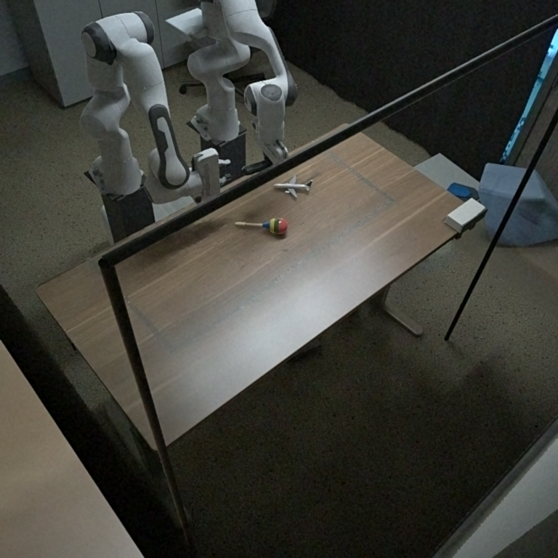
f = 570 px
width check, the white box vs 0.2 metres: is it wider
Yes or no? No.
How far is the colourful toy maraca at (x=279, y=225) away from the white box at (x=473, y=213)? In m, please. 0.73
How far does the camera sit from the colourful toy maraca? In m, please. 2.01
